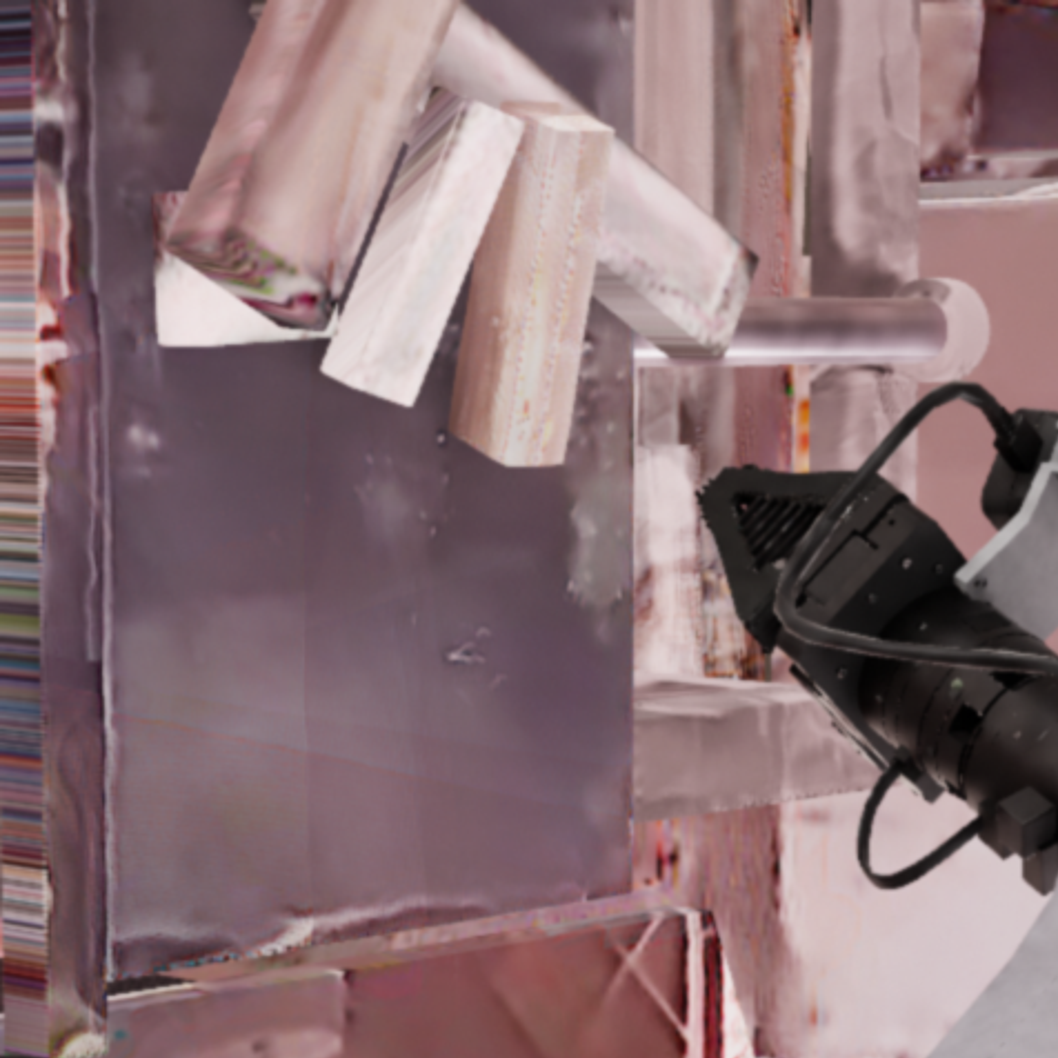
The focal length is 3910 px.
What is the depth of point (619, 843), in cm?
159.9
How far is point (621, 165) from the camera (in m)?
1.524
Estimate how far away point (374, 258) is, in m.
1.441
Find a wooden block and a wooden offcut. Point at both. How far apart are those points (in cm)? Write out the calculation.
Wooden block: pixel (296, 245), depth ~ 137.1 cm
Wooden offcut: pixel (472, 141), depth ~ 143.0 cm
Offset in the image plane ~ 7.4 cm
Depth offset = 143.0 - 137.1 = 5.9 cm
Distance = sqrt(offset in the image plane**2 + depth offset**2) = sqrt(7.4**2 + 5.9**2) = 9.5 cm
